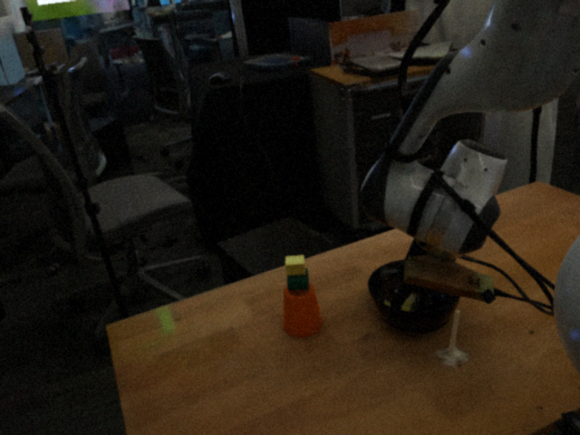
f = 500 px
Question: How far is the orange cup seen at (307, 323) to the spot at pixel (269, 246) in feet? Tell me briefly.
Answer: It comes to 2.8ft.

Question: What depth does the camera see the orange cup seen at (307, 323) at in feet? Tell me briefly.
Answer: That's 3.0ft.

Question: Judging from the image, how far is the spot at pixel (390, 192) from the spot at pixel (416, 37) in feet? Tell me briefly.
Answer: Roughly 0.7ft.

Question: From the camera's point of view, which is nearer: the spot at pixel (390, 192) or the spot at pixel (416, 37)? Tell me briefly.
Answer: The spot at pixel (416, 37) is closer to the camera.

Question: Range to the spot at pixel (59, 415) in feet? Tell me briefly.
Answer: Its depth is about 6.0ft.

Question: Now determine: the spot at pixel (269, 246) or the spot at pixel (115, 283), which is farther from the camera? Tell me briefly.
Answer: The spot at pixel (269, 246) sits farther back.

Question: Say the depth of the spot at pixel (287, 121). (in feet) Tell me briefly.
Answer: That's 8.4ft.

